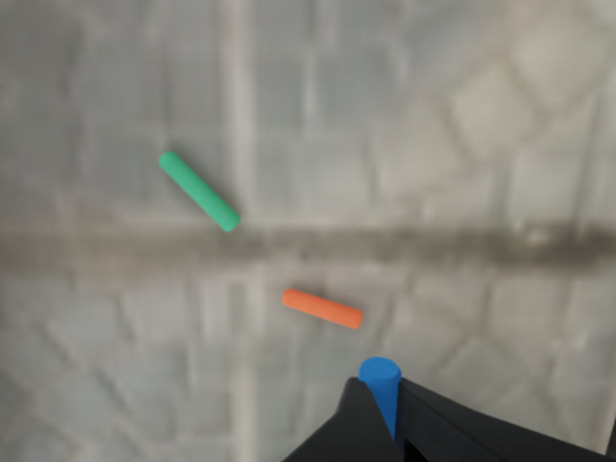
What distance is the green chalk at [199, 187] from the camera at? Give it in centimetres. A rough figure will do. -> I'd say 21 cm.
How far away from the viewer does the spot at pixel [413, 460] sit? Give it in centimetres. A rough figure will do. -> Its depth is about 10 cm.
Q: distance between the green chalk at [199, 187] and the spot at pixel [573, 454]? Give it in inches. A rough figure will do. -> That's roughly 7 in.
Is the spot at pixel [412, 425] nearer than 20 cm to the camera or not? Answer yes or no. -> yes
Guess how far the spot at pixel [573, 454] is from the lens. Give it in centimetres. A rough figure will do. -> Maybe 6 cm.
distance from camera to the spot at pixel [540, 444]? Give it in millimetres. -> 63 mm or so.
